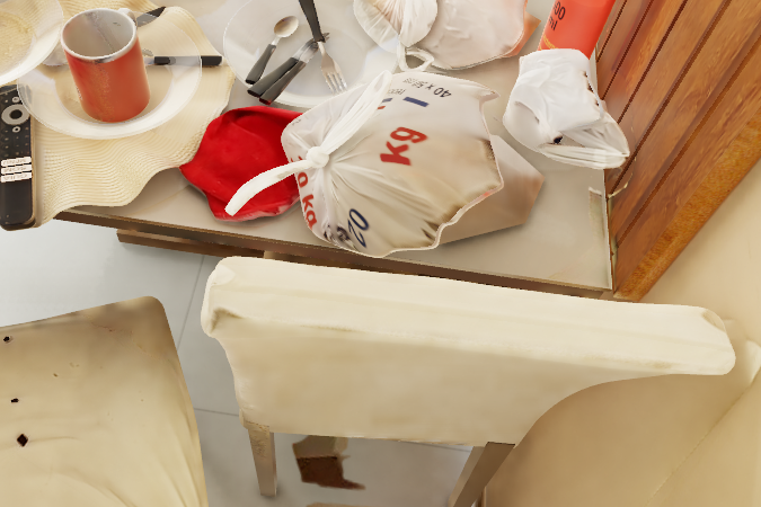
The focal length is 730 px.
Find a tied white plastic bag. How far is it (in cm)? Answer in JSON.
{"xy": [436, 174], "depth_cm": 69.2}
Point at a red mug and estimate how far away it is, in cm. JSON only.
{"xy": [103, 32], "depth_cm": 85.6}
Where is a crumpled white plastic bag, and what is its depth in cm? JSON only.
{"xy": [563, 99], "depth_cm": 79.1}
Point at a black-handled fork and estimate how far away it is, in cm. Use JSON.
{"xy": [330, 68], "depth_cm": 93.0}
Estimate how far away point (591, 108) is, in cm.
79.0
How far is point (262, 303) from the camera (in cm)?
54.0
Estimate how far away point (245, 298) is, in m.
0.540
